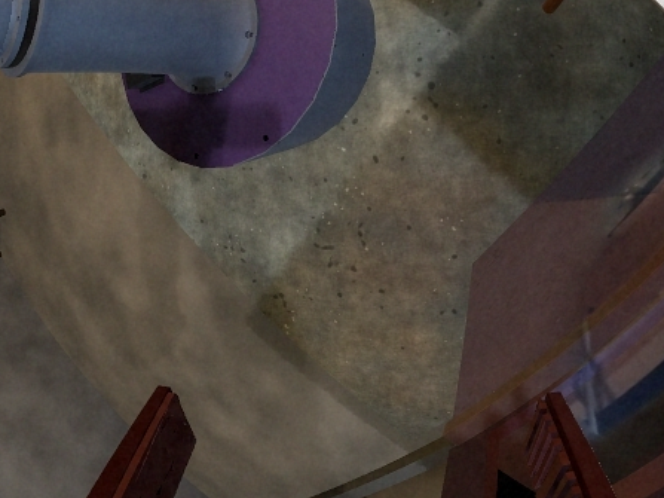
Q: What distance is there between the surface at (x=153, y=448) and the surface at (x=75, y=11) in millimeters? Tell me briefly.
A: roughly 503 mm
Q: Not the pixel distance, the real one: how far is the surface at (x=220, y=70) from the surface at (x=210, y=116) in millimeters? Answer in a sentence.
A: They're about 105 mm apart.
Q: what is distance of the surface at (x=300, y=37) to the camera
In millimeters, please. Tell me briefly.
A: 637 mm.
